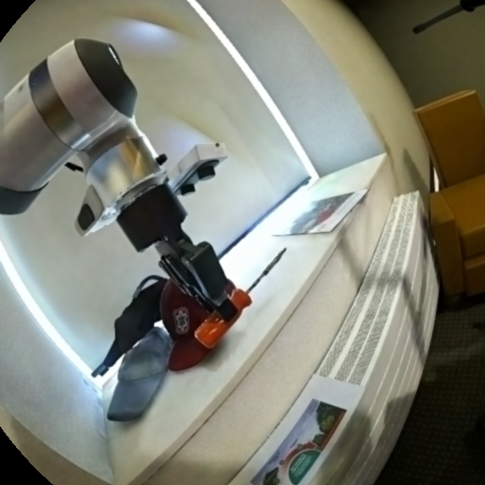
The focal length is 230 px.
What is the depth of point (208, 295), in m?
0.222
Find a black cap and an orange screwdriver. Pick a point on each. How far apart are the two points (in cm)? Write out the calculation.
Black cap: at (130, 319), depth ≈ 42.1 cm
Orange screwdriver: at (210, 338), depth ≈ 24.5 cm
Difference across the image ≈ 25.1 cm
Depth difference = 42.1 − 24.5 = 17.6 cm
Total distance = √(difference across the image² + depth difference²) = √(25.1² + 17.6²) = 30.7 cm
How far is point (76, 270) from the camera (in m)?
0.458
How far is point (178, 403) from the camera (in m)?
0.270
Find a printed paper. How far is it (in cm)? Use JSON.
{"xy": [315, 217], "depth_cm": 67.3}
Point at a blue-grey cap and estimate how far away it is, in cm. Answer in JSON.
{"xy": [144, 363], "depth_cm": 34.4}
